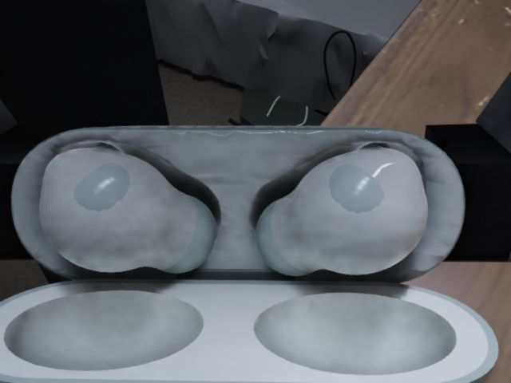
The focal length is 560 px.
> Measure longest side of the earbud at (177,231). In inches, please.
0.9 inches.
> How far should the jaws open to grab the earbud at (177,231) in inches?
0.6 inches.
